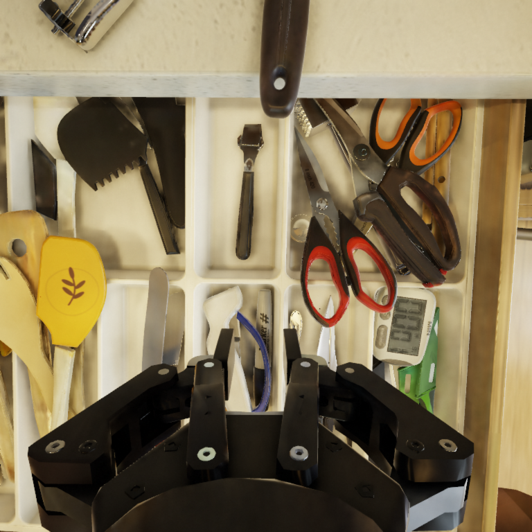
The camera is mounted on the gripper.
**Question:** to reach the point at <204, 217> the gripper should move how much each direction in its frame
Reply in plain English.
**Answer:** Move 6.4 cm left, 4.8 cm up and 20.7 cm forward.

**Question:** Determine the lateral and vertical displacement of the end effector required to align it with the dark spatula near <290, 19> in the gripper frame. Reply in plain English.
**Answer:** The sideways and vertical offset from the gripper's axis to the dark spatula near <290, 19> is 1.9 cm right and 18.8 cm up.

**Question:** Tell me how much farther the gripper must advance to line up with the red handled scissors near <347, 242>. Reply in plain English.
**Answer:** 16.8 cm in the pointing direction.

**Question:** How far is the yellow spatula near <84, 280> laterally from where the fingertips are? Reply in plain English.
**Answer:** Approximately 17.8 cm left.

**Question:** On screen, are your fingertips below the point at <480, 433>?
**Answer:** No.

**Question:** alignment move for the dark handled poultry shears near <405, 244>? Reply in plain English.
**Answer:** Move 13.8 cm right and 2.9 cm up to align with the dark handled poultry shears near <405, 244>.

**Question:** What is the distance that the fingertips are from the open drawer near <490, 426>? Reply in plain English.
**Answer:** Approximately 26.5 cm.

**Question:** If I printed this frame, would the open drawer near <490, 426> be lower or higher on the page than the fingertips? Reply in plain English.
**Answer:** In the frame, the open drawer near <490, 426> appears lower than the fingertips.

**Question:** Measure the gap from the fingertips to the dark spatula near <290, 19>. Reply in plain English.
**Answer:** Something like 20.2 cm.

